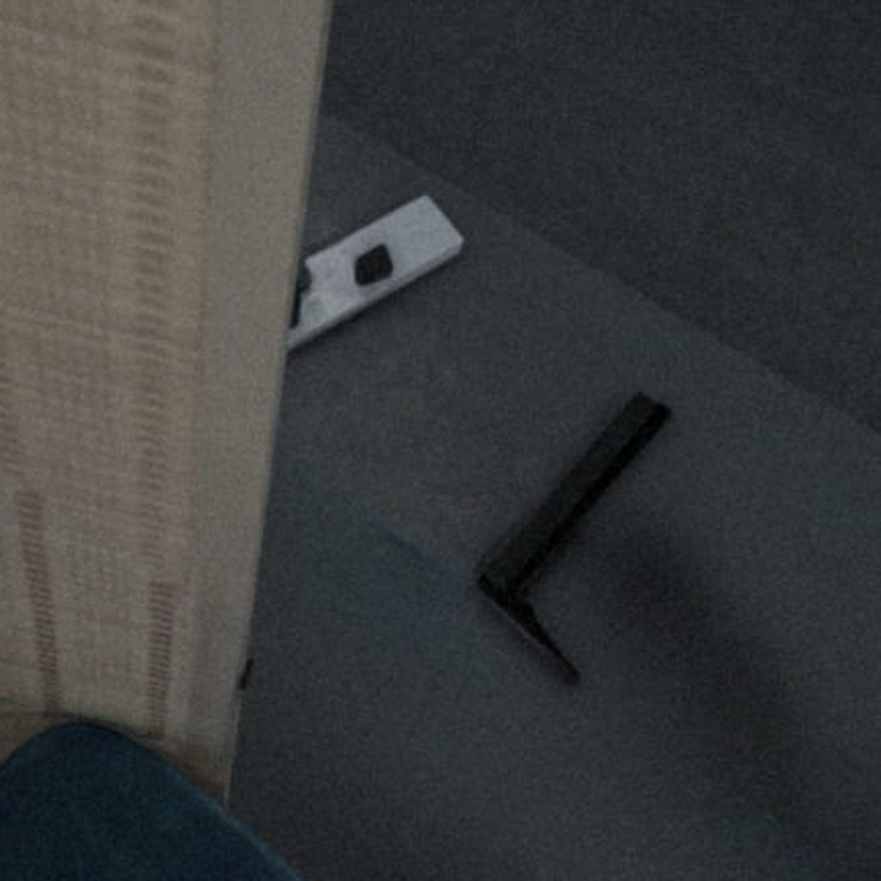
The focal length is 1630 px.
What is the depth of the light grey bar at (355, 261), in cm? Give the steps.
Physical span ≈ 9.2 cm
Opposite edges: (342, 238), (378, 299)
Span in pixels = sqrt((378 - 342)^2 + (299 - 238)^2) = 71 px
Depth = focal length * physical span / span in pixels = 1630 * 9.2 / 71 = 211.2 cm
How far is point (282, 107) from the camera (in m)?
0.492
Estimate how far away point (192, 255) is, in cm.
57.3
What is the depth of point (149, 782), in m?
1.007
